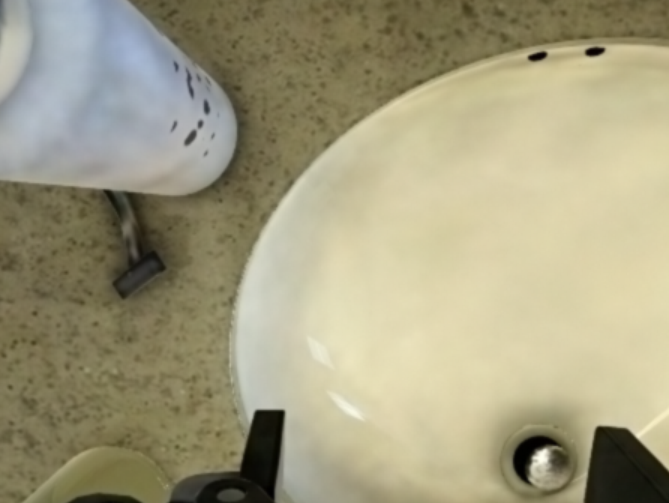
Q: What's the additional depth of the basin stopper near (x=546, y=475) compared with the tall white bottle near (x=155, y=102)?
A: Around 30.9 cm
Q: The surface at (x=326, y=27) — depth?
A: Around 40.2 cm
Q: I'm wondering how far the basin stopper near (x=546, y=475) is from the tall white bottle near (x=155, y=102).
A: Around 44.6 cm
Q: How far does the camera sit from the surface at (x=534, y=494)?
A: Around 56.5 cm
Q: Does the surface at (x=120, y=218) or the surface at (x=471, y=153) sit farther from the camera?
A: The surface at (x=471, y=153)
Q: what depth is the surface at (x=99, y=92) at
A: Around 19.5 cm
Q: Measure how far the surface at (x=326, y=27) and the surface at (x=471, y=153) are from each other.
A: Around 15.6 cm
Q: I want to know how far the surface at (x=566, y=346) is from the camera.
A: Around 55.6 cm
